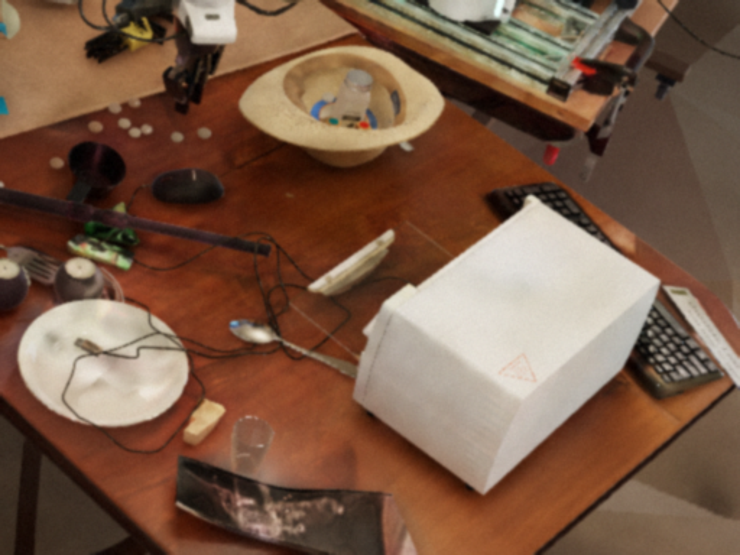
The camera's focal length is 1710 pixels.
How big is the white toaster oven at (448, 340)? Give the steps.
True size ≈ 39.4 cm
Opposite edges: (368, 414), (575, 225)
Apparent size = √((575 - 368)² + (414 - 225)²) = 280 px
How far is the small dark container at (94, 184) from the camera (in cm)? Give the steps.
True size ≈ 8.4 cm
Opposite edges: (69, 170), (125, 174)
Apparent size = √((125 - 69)² + (174 - 170)²) = 56 px
Distance from the camera = focal length · true size / apparent size = 1710 · 8.4 / 56 = 256.5 cm
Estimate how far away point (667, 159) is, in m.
4.247
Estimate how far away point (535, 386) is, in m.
2.131
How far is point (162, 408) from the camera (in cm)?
220.6
